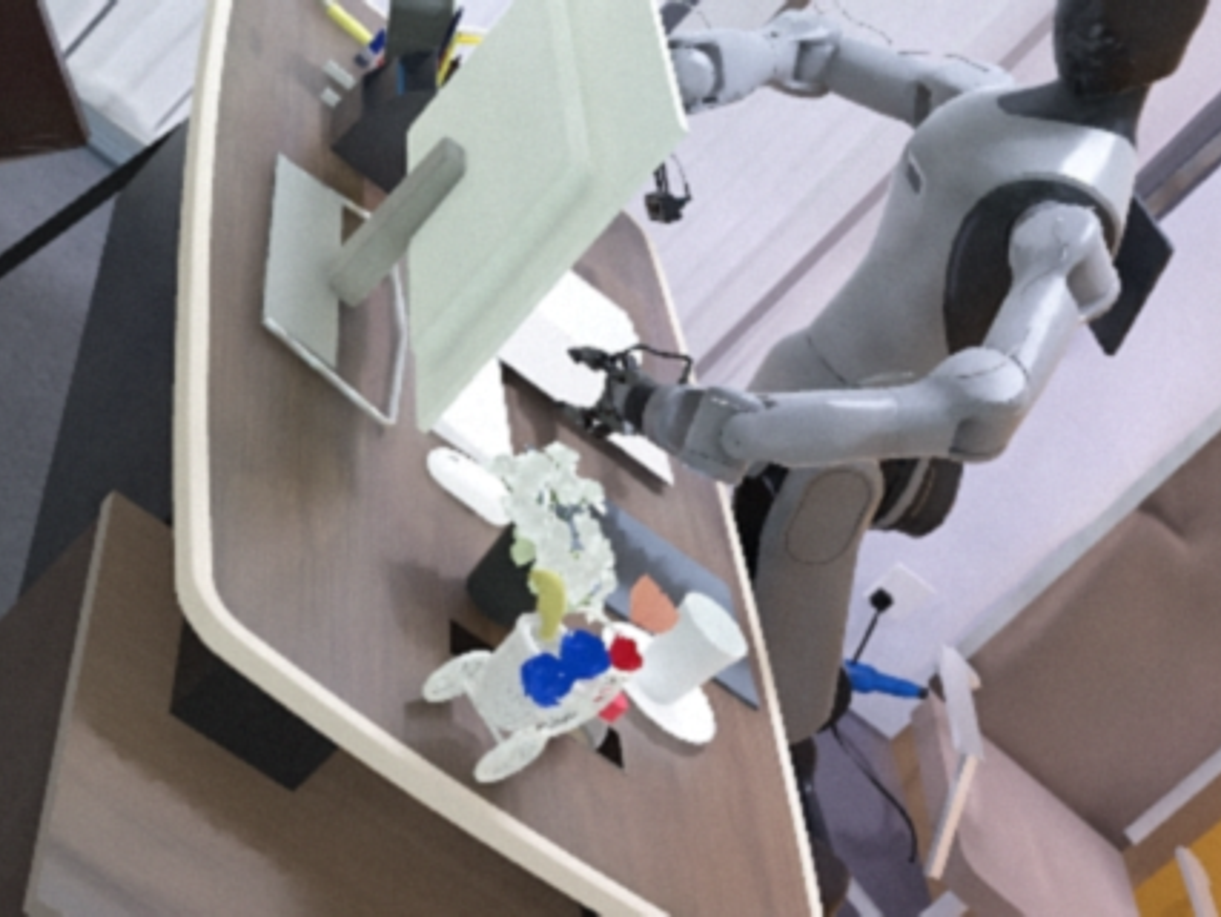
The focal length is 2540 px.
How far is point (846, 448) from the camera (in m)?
2.886
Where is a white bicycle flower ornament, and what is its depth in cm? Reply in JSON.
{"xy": [566, 669], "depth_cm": 223.2}
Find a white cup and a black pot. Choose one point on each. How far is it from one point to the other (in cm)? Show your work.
White cup: at (683, 654), depth ≈ 266.7 cm
Black pot: at (508, 557), depth ≈ 253.7 cm
Gap across the image ≈ 20.7 cm
Depth gap = 266.7 − 253.7 = 13.0 cm
Distance = √(gap across the image² + depth gap²) = √(20.7² + 13.0²) = 24.4 cm
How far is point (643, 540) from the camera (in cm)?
299.8
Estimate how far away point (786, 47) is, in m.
3.640
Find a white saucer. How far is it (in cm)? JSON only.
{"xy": [686, 714], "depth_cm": 273.4}
